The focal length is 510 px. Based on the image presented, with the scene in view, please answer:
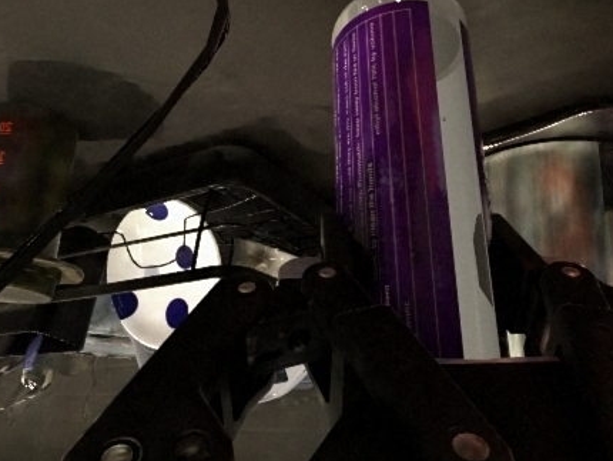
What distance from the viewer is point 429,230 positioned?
0.132 meters

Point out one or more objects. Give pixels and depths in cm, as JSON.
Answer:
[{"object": "dark cylindrical container", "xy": [7, 211], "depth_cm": 35.6}]

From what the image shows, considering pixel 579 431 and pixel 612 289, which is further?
pixel 612 289

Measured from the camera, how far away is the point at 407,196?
0.136 meters

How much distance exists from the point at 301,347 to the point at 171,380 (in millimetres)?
39

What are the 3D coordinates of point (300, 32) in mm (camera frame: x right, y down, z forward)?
(-3, -116, 304)

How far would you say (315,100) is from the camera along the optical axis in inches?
14.50

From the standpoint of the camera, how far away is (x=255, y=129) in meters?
0.408

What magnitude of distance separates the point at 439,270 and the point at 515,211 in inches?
10.54

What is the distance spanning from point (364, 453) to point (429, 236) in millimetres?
69

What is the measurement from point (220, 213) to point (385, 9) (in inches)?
15.99

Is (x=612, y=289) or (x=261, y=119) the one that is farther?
(x=261, y=119)

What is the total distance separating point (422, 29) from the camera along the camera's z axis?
0.154 metres

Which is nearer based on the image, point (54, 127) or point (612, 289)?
point (612, 289)

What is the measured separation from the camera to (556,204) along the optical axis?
355mm

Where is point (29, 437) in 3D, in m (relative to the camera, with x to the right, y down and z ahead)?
(-0.554, 0.416, 1.034)

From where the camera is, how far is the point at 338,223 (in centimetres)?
15.0

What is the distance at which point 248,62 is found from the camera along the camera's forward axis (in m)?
0.331
